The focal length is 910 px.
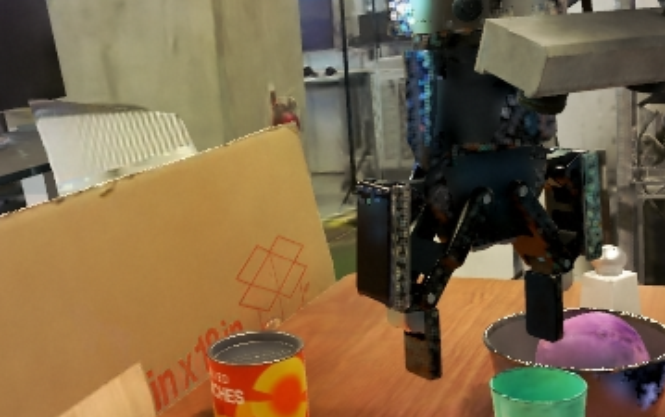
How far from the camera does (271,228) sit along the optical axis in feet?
3.021

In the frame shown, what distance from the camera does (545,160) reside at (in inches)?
19.38

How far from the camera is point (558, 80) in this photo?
366 mm

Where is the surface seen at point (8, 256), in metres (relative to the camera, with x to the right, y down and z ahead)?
(-0.212, 0.032, 0.579)

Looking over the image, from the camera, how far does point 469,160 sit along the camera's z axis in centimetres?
46.2

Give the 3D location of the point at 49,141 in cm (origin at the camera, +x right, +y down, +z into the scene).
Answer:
(-59.7, -14.0, 187.3)

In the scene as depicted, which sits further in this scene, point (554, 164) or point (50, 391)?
point (50, 391)

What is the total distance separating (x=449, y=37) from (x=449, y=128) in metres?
0.043

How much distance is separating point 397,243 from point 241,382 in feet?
0.648

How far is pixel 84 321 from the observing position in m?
0.637

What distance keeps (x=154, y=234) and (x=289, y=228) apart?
0.247 metres

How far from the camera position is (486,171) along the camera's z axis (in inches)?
18.47

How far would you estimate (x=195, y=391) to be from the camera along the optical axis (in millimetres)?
687

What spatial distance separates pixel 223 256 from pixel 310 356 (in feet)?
0.449

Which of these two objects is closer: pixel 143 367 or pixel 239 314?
pixel 143 367

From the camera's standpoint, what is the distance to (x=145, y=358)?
0.691 m

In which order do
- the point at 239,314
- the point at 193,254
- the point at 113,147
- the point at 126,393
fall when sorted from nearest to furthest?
1. the point at 126,393
2. the point at 193,254
3. the point at 239,314
4. the point at 113,147
